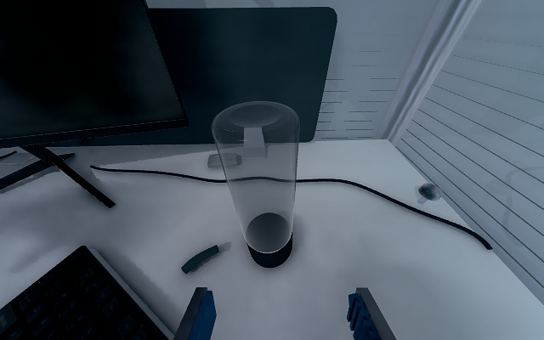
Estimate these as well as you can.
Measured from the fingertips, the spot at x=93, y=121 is 35cm away.
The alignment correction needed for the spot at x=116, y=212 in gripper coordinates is 27cm to the left and 7cm down.
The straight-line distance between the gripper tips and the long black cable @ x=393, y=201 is 29cm.
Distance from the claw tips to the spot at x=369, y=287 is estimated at 17cm.
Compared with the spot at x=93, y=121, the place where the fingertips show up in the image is lower.
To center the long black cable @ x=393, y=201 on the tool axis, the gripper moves 21cm to the right and 5cm down.
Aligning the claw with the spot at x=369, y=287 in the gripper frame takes 11cm to the right and 10cm down.
